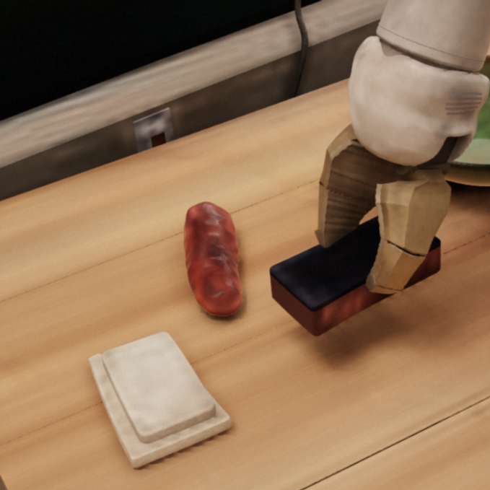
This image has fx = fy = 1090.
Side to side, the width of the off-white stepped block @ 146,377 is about seven centimetres.
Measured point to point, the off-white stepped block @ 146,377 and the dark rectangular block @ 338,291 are fifteen centimetres apart.
